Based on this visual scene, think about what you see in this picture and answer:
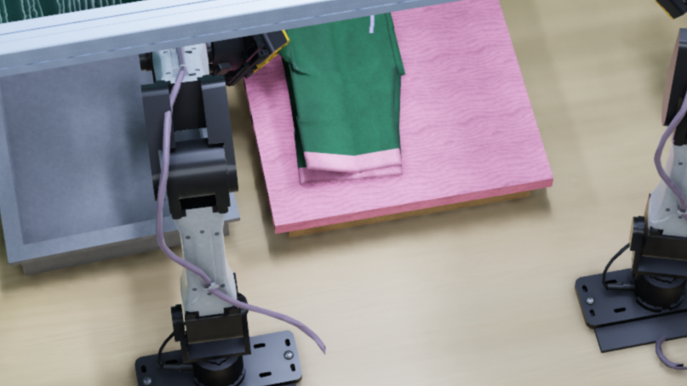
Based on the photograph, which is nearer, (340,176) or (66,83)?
(340,176)

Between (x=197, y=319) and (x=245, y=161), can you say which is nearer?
(x=197, y=319)

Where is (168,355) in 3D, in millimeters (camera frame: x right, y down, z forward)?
(-216, 201, 2273)

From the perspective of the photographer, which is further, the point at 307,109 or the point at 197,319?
the point at 307,109

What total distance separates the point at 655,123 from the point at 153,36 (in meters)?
1.19

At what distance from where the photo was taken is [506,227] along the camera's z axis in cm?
238.8

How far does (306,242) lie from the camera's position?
237.5 cm

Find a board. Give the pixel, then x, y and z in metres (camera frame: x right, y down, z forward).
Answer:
(465,56), at (0.161, -0.181, 2.443)

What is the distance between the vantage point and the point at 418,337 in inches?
90.74

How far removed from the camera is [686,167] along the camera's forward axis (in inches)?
82.18

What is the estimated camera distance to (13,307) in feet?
7.63

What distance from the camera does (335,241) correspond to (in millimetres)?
2376

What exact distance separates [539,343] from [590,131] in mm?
329

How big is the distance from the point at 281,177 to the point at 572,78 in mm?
446

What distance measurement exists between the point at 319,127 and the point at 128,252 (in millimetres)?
294

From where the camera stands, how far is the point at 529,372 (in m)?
2.28

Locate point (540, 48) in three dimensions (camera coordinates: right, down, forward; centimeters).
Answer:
(27.1, -19.9, 253.7)

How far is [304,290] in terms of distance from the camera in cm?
233.9
